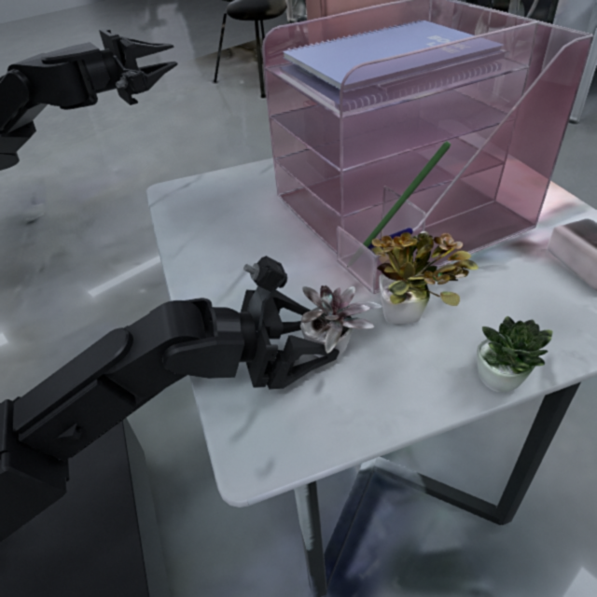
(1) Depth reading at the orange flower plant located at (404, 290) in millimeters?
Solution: Depth: 557mm.
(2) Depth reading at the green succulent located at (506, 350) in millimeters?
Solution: Depth: 519mm.
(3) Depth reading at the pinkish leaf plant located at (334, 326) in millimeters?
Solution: Depth: 557mm.
